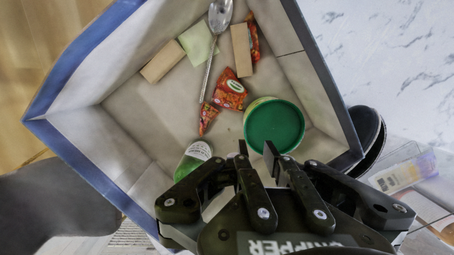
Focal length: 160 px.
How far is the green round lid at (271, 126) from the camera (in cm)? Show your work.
Physical span ≈ 8.7 cm
Endpoints: (243, 128), (304, 125)
Apparent span = √((304 - 243)² + (128 - 125)²) = 61 px
Depth = focal length × physical span / apparent span = 160 × 8.7 / 61 = 22.8 cm
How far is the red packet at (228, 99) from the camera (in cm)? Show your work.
Physical span ≈ 5.7 cm
Endpoints: (213, 92), (242, 106)
Apparent span = √((242 - 213)² + (106 - 92)²) = 32 px
Depth = focal length × physical span / apparent span = 160 × 5.7 / 32 = 28.5 cm
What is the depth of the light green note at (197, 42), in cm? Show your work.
Physical span ≈ 4.9 cm
Endpoints: (184, 50), (211, 36)
Apparent span = √((211 - 184)² + (50 - 36)²) = 30 px
Depth = focal length × physical span / apparent span = 160 × 4.9 / 30 = 26.1 cm
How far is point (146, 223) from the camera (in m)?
0.24
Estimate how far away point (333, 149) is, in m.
0.23
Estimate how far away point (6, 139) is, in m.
1.09
